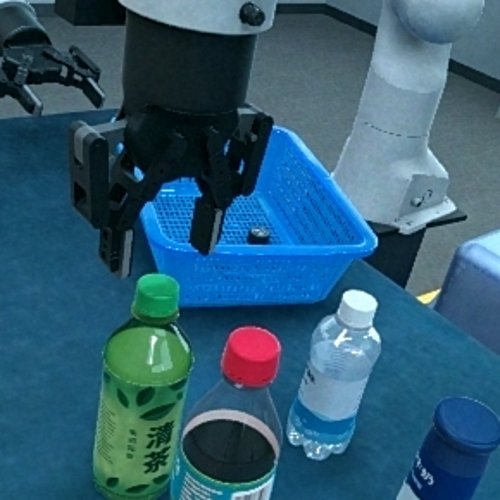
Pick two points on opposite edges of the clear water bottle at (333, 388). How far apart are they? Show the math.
Real size ~ 5.4 cm
Opposite edges: (303, 379), (361, 396)
Apparent size = sqrt((361 - 303)**2 + (396 - 379)**2) = 60 px
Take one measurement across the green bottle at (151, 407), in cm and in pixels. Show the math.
Real size ~ 6.2 cm
Opposite edges: (100, 399), (182, 412)
Apparent size = sqrt((182 - 100)**2 + (412 - 399)**2) = 83 px
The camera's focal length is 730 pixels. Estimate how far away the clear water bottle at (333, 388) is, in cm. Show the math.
Distance = focal length * real size / apparent size = 730 * 5.4 / 60 = 65.7 cm
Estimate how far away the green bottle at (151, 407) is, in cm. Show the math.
Distance = focal length * real size / apparent size = 730 * 6.2 / 83 = 54.5 cm
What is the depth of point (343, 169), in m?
1.106
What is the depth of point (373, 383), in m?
0.787
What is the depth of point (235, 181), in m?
0.501
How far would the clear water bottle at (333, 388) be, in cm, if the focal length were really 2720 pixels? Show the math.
Distance = focal length * real size / apparent size = 2720 * 5.4 / 60 = 244.8 cm
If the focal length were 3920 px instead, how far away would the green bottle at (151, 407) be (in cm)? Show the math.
Distance = focal length * real size / apparent size = 3920 * 6.2 / 83 = 292.8 cm
